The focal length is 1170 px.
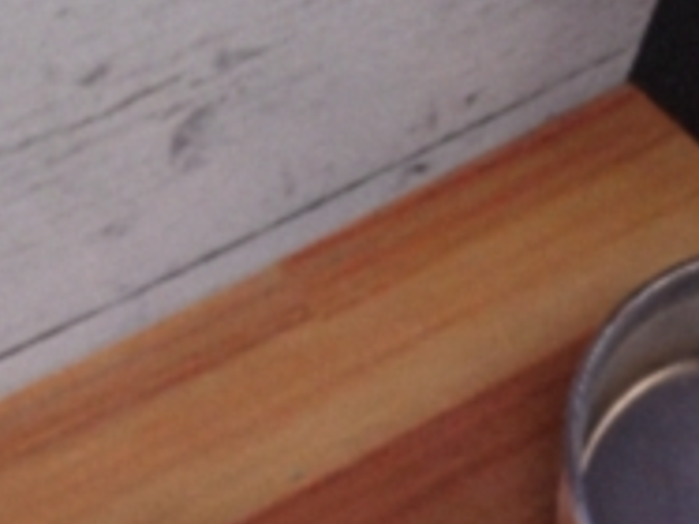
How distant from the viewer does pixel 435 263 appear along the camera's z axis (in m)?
0.259

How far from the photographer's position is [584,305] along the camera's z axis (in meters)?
0.256

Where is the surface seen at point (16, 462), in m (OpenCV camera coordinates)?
(-0.065, 0.040, 0.223)

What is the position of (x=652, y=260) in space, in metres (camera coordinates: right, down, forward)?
(0.063, 0.000, 0.264)

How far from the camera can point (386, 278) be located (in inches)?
10.08

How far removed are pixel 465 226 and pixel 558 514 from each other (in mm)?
70

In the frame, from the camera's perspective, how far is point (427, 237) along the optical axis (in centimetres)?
26.3

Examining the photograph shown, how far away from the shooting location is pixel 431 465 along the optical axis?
9.10 inches

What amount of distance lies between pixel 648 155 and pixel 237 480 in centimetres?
12.3

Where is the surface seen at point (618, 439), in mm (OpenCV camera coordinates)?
(50, 34, 237)

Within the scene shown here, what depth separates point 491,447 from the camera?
23.5 centimetres

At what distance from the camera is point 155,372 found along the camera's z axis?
238 millimetres

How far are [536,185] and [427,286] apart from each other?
38 millimetres

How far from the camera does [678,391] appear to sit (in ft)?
0.801

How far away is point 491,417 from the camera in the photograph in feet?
0.783

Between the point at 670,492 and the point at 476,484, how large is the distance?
3.5 centimetres
